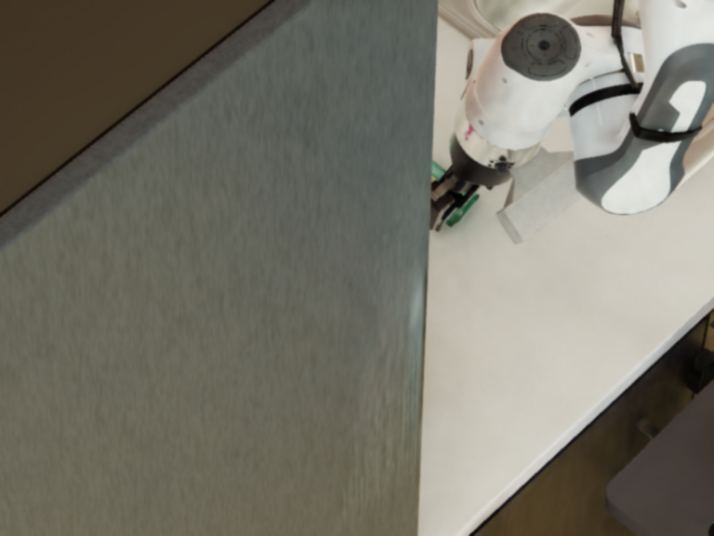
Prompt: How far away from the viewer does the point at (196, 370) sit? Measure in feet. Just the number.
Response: 6.6

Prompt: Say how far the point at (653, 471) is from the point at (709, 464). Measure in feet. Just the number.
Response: 0.2

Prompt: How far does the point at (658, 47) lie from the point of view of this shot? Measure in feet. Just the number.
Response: 8.1

